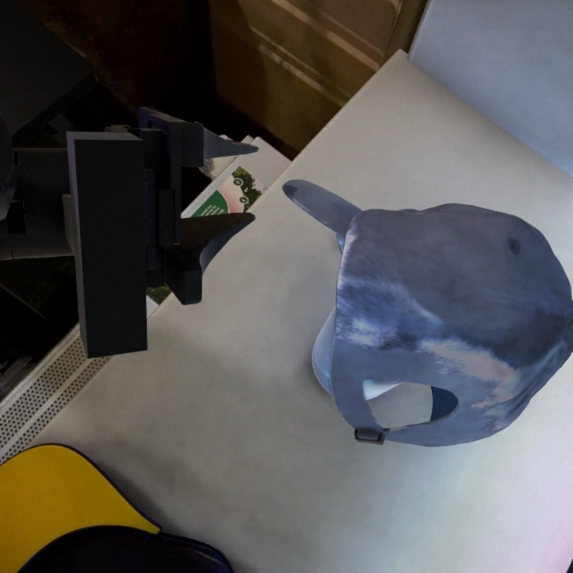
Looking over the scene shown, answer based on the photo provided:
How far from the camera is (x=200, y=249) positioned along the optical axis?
331 mm

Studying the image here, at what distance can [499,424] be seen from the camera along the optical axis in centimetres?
34.5

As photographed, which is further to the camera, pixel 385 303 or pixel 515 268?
pixel 515 268

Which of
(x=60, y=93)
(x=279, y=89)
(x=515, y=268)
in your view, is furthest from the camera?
(x=279, y=89)

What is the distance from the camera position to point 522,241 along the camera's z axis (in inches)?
12.15

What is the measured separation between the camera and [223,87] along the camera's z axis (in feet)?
4.519

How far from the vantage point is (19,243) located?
0.281m

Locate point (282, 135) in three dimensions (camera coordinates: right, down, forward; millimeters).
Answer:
(-10, -361, 1363)

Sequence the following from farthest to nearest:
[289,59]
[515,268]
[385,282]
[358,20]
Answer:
1. [289,59]
2. [358,20]
3. [515,268]
4. [385,282]

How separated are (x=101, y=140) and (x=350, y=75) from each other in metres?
0.898

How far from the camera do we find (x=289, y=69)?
3.732 ft

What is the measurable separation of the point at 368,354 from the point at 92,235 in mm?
148

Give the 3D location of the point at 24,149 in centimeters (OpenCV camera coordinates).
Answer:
(-13.2, -6.9, 28.7)

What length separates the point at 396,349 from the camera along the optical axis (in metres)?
0.285

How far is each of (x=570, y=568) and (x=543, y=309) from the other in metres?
0.238

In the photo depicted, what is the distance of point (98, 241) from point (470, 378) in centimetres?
19.4

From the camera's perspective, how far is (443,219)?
0.294 m

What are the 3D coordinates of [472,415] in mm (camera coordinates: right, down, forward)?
(105, 73, 323)

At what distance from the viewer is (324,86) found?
1104 mm

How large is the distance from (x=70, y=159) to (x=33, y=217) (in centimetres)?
6.5

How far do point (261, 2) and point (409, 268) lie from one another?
921mm

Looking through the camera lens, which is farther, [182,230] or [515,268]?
[182,230]

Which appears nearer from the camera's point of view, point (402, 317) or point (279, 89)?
point (402, 317)
